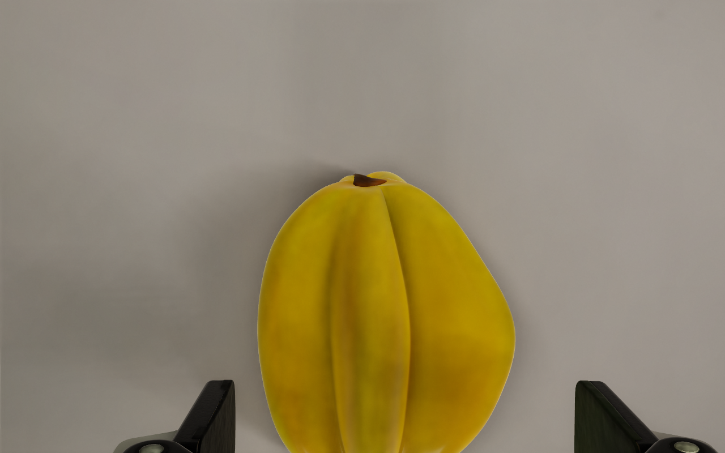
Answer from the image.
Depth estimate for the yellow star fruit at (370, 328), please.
Roughly 0.190 meters.

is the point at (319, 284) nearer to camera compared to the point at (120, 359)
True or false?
True

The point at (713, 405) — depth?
0.270 meters or so.

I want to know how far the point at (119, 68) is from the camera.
Roughly 0.246 meters from the viewpoint.

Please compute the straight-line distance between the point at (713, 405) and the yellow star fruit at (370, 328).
They're about 0.157 meters apart.

